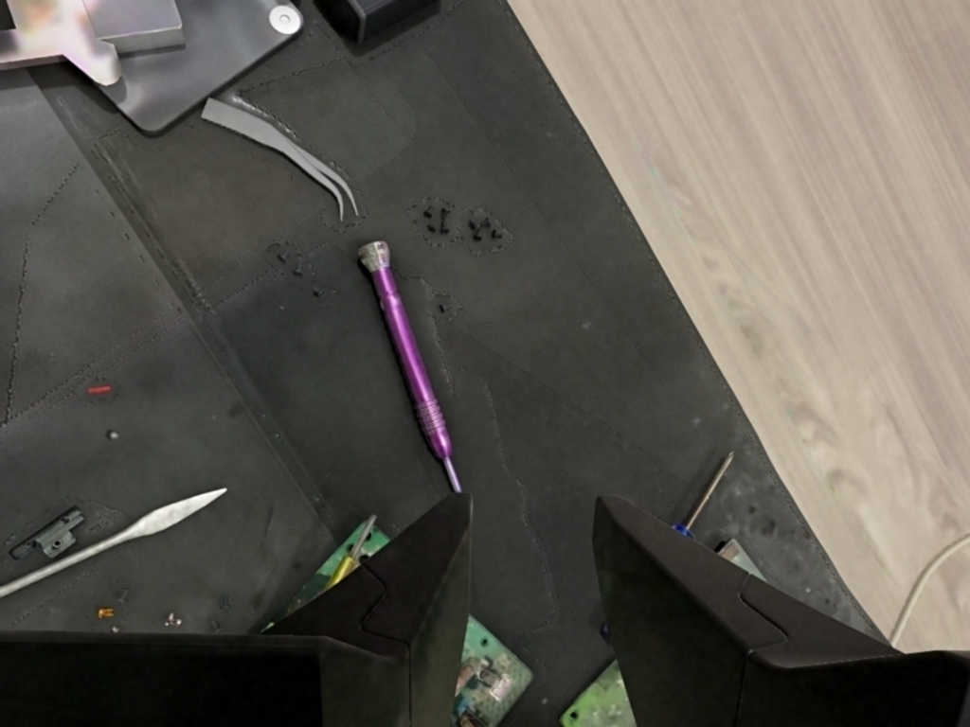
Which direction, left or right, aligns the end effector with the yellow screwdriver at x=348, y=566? Left
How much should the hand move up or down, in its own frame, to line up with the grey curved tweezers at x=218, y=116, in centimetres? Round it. 9 centimetres up
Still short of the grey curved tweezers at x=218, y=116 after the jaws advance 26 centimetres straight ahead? No
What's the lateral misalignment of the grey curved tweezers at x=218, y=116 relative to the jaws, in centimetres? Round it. 12 centimetres to the left
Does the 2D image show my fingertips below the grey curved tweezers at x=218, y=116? Yes
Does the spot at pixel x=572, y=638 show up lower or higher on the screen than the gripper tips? Lower
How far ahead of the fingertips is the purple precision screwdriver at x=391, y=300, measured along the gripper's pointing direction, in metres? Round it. Approximately 0.16 metres
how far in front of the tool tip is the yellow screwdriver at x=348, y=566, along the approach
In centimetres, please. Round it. Approximately 10 centimetres
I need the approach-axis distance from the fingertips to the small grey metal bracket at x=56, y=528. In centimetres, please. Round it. Approximately 10 centimetres
